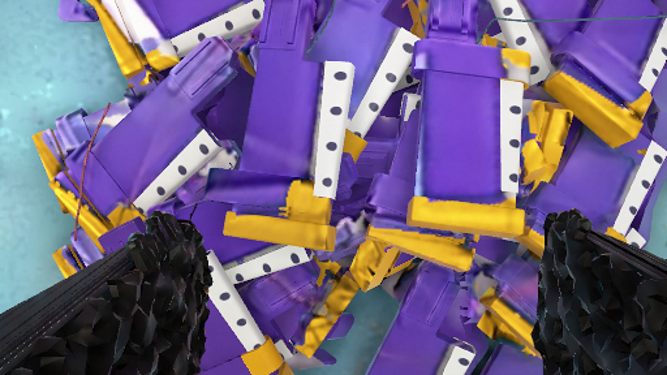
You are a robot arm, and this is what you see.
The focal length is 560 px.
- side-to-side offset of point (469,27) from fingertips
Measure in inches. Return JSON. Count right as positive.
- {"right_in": 1.6}
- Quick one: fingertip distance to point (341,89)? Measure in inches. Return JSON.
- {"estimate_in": 4.2}
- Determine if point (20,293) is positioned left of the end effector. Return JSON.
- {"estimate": true}
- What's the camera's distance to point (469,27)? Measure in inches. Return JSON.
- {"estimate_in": 7.5}
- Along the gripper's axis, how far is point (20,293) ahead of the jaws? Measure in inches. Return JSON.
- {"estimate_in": 4.4}
